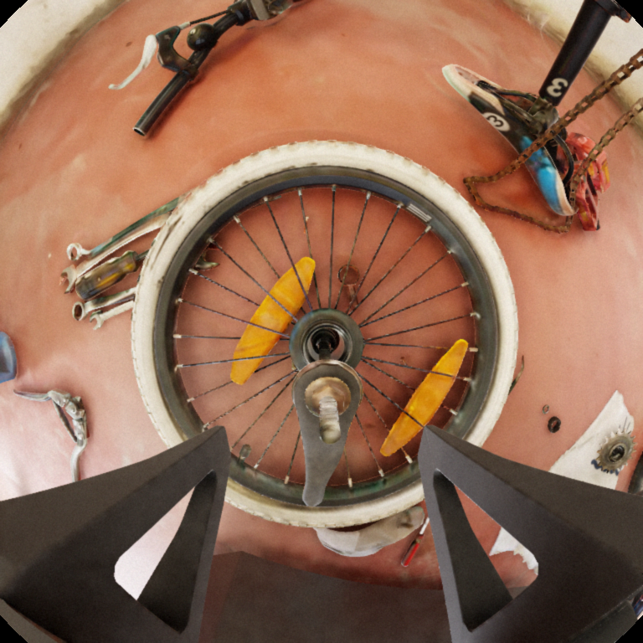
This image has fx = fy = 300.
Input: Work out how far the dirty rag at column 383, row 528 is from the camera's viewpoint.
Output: About 27.2 cm from the camera.
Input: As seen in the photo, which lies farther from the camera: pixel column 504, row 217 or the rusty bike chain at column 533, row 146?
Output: That's pixel column 504, row 217.
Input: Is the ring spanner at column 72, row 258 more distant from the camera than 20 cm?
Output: Yes.
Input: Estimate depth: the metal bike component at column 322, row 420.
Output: Maybe 13.3 cm.
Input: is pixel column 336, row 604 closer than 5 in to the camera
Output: No.
